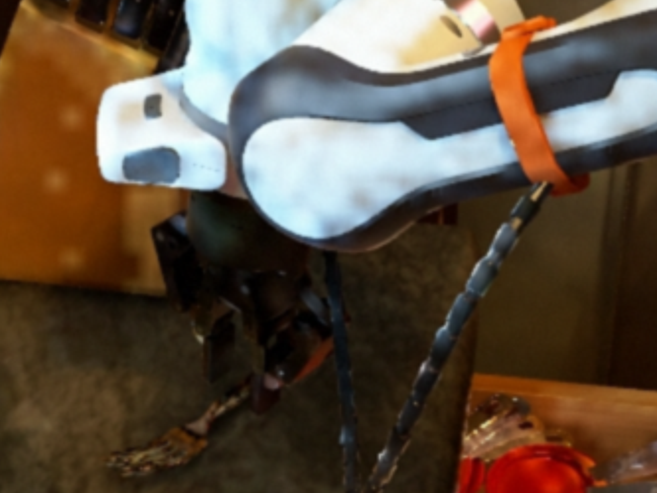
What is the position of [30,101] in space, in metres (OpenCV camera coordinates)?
(-0.185, -0.090, 1.118)

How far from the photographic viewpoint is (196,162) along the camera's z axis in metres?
0.949

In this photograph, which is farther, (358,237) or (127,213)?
(127,213)

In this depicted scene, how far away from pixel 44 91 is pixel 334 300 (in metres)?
0.245

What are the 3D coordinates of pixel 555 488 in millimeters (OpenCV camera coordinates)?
(157, 167, 1240)

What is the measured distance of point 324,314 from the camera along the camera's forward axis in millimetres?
1018

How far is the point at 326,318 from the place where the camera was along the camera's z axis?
1016mm

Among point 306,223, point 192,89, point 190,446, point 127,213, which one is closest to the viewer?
point 306,223

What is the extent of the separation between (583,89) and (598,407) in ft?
1.816

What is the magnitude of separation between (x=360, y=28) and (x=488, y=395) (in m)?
0.492

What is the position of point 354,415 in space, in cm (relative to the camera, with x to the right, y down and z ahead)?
(1.4, 8.9, 94.5)

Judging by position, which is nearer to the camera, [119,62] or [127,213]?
[119,62]

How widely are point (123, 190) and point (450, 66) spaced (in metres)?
0.423

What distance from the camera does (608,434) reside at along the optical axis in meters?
1.272

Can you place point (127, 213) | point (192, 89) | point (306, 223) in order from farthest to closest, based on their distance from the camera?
point (127, 213) → point (192, 89) → point (306, 223)

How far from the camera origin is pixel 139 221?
1164 millimetres

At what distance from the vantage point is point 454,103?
0.766 m

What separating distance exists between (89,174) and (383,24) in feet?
1.192

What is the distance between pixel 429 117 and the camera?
77.4cm

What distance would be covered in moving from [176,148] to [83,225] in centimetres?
24.5

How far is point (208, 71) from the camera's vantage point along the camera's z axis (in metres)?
0.926

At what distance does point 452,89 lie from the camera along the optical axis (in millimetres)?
765
